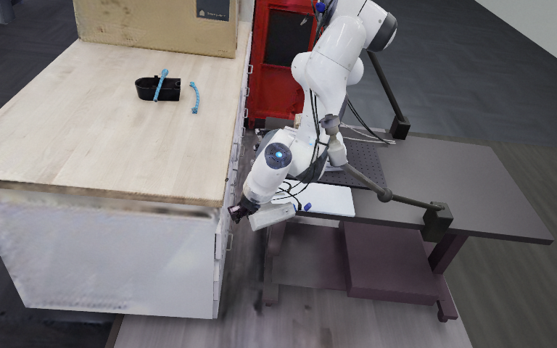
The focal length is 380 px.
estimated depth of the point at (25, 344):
155 cm
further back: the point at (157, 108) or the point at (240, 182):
the point at (240, 182)
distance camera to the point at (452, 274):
211 cm
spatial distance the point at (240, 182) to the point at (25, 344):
138 cm
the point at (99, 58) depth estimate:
172 cm
